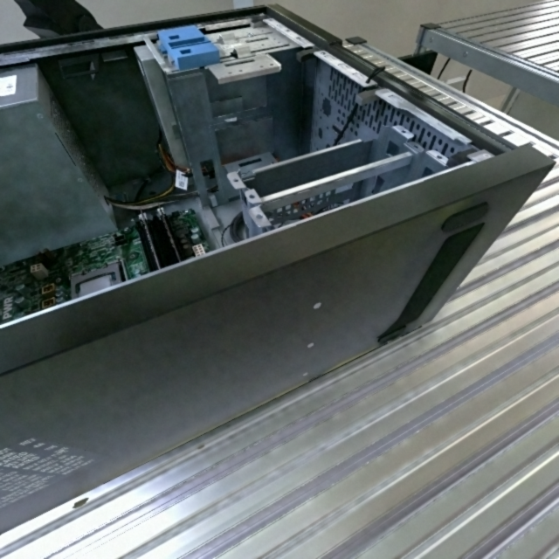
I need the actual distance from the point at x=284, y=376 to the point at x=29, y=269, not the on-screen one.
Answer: Around 30.0 centimeters.
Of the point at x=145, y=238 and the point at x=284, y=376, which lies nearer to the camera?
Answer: It's the point at x=284, y=376.
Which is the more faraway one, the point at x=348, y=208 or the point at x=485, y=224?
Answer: The point at x=485, y=224 is the more distant one.
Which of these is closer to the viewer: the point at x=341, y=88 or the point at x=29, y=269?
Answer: The point at x=341, y=88.
